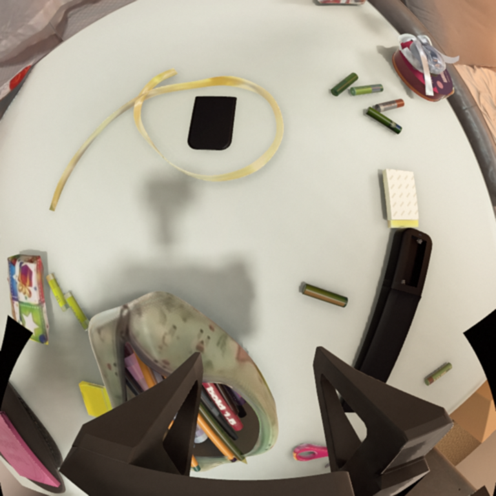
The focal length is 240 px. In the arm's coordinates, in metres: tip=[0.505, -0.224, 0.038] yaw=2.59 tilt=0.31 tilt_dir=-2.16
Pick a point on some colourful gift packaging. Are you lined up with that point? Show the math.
Colourful gift packaging: pixel (27, 312)
Going straight down, the gripper lands at: (252, 311)
Gap right in the image ≈ -0.245 m
Gap up in the image ≈ -0.014 m
Image right, in the arm's axes = (cos(yaw), sin(yaw)) = (cos(2.59), sin(2.59)) = (-0.852, 0.524)
Image up, in the arm's axes = (-sin(yaw), cos(yaw)) = (-0.524, -0.852)
Move = gap right × image right + gap up × image up = -0.245 × (-0.852, 0.524) + (-0.014) × (-0.524, -0.852) = (0.216, -0.116) m
Target = tip + move = (0.505, -0.224) + (0.216, -0.116) = (0.721, -0.340) m
Length of the move = √(0.216² + (-0.116)²) = 0.245 m
Lined up (within 0.02 m)? 0.245 ≥ 0.02, so no
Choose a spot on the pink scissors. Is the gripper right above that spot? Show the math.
Pink scissors: pixel (321, 451)
Going straight down, the gripper lands at: (252, 311)
Gap right in the image ≈ 0.081 m
Gap up in the image ≈ -0.181 m
Image right, in the arm's axes = (cos(yaw), sin(yaw)) = (cos(2.59), sin(2.59)) = (-0.852, 0.524)
Image up, in the arm's axes = (-sin(yaw), cos(yaw)) = (-0.524, -0.852)
Move = gap right × image right + gap up × image up = 0.081 × (-0.852, 0.524) + (-0.181) × (-0.524, -0.852) = (0.026, 0.197) m
Target = tip + move = (0.505, -0.224) + (0.026, 0.197) = (0.531, -0.027) m
Length of the move = √(0.026² + 0.197²) = 0.199 m
Lined up (within 0.02 m)? 0.199 ≥ 0.02, so no
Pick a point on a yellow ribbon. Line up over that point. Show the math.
Yellow ribbon: pixel (212, 81)
Going straight down, the gripper lands at: (252, 311)
Gap right in the image ≈ -0.040 m
Gap up in the image ≈ 0.227 m
Image right, in the arm's axes = (cos(yaw), sin(yaw)) = (cos(2.59), sin(2.59)) = (-0.852, 0.524)
Image up, in the arm's axes = (-sin(yaw), cos(yaw)) = (-0.524, -0.852)
Move = gap right × image right + gap up × image up = -0.040 × (-0.852, 0.524) + 0.227 × (-0.524, -0.852) = (-0.085, -0.214) m
Target = tip + move = (0.505, -0.224) + (-0.085, -0.214) = (0.420, -0.438) m
Length of the move = √((-0.085)² + (-0.214)²) = 0.230 m
Lined up to begin with (within 0.02 m)? 0.230 ≥ 0.02, so no
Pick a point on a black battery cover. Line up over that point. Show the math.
Black battery cover: pixel (214, 114)
Going straight down, the gripper lands at: (252, 311)
Gap right in the image ≈ -0.036 m
Gap up in the image ≈ 0.184 m
Image right, in the arm's axes = (cos(yaw), sin(yaw)) = (cos(2.59), sin(2.59)) = (-0.852, 0.524)
Image up, in the arm's axes = (-sin(yaw), cos(yaw)) = (-0.524, -0.852)
Move = gap right × image right + gap up × image up = -0.036 × (-0.852, 0.524) + 0.184 × (-0.524, -0.852) = (-0.066, -0.176) m
Target = tip + move = (0.505, -0.224) + (-0.066, -0.176) = (0.439, -0.400) m
Length of the move = √((-0.066)² + (-0.176)²) = 0.188 m
Lined up to begin with (within 0.02 m)? 0.188 ≥ 0.02, so no
